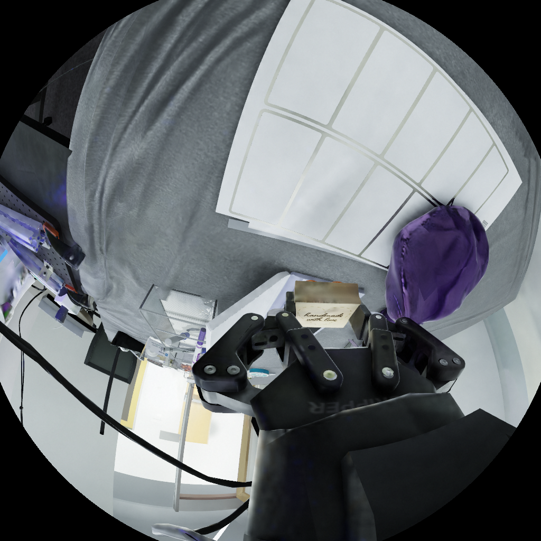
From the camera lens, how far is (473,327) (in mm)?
1006

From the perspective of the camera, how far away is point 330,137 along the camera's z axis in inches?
4.91

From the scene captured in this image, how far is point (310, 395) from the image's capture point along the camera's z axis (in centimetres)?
6.5

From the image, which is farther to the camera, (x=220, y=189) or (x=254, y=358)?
(x=220, y=189)

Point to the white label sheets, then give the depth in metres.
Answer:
(362,114), 0.106 metres

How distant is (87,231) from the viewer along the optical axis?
20.2 cm

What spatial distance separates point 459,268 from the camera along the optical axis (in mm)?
121

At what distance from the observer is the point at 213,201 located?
18.2 cm

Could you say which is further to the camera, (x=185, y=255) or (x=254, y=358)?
(x=185, y=255)

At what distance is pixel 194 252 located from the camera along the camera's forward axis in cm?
24.1

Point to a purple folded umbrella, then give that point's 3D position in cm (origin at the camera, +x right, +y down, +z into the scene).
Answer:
(421, 276), at (13.7, 0.6, 14.8)

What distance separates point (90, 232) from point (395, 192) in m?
0.38

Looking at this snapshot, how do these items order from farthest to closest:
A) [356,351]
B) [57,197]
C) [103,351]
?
1. [103,351]
2. [57,197]
3. [356,351]

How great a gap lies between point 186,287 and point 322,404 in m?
0.29

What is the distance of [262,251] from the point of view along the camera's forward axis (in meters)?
0.23

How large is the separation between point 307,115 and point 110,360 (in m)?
1.92

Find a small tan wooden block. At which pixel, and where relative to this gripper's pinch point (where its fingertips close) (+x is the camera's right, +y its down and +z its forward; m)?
[329, 296], offset (-0.001, -0.008, -0.025)

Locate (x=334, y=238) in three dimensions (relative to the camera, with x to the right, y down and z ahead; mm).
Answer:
(67, -34, 202)

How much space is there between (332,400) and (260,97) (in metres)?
0.18

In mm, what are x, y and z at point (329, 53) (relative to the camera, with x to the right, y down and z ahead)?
(39, -144, 73)
